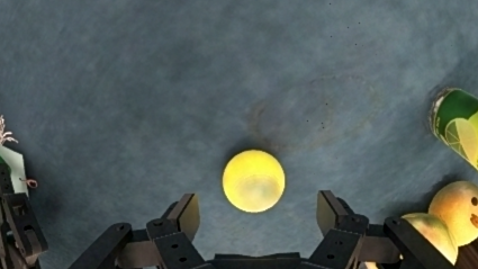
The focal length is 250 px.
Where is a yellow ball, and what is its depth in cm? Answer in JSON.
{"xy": [247, 182], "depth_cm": 18.1}
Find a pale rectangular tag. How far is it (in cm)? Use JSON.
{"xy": [12, 159], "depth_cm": 17.1}
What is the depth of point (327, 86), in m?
0.20
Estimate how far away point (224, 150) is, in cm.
21.6
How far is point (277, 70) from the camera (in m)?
0.19
